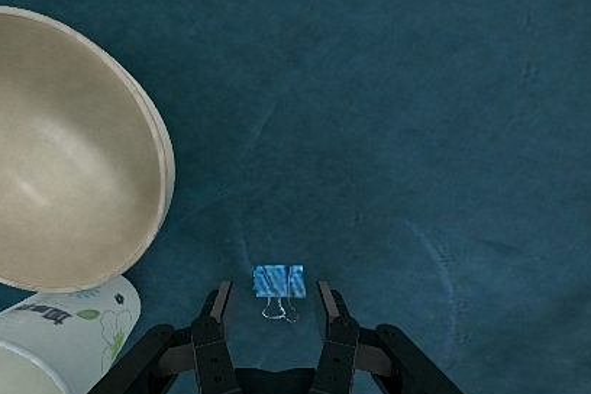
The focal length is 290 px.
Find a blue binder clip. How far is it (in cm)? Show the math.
Pixel: (261, 281)
Opposite edges: (255, 294), (305, 294)
Size in the image = 305 − 255 = 50 px
True size ≈ 3.2 cm
Depth = focal length × true size / size in the image = 290 × 3.2 / 50 = 18.6 cm
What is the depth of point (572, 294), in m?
0.193
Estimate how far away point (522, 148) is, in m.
0.169
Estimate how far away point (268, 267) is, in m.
0.190
